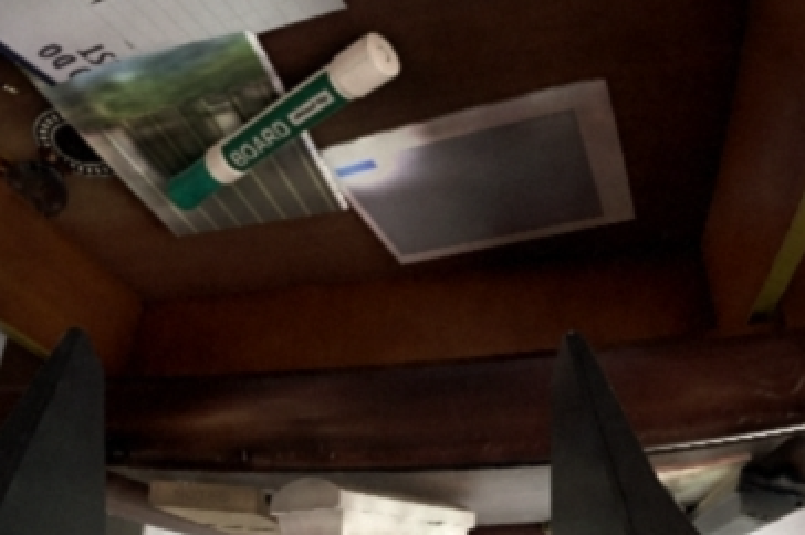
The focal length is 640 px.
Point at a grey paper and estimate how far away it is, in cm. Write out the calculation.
Pixel: (560, 173)
Edge pixels: (355, 207), (620, 146)
Span in pixels = sqrt((620 - 355)^2 + (207 - 146)^2) = 272 px
Actual span ≈ 12.7 cm
Depth = focal length * actual span / span in pixels = 640 * 12.7 / 272 = 29.9 cm
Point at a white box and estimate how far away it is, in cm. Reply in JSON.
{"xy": [350, 516], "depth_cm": 33.9}
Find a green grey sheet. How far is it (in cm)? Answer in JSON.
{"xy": [180, 91], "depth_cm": 23.6}
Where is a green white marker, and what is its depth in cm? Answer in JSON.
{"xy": [310, 100], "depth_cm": 22.4}
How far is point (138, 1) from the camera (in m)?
0.191
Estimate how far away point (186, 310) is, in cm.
40.0
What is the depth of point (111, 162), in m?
0.273
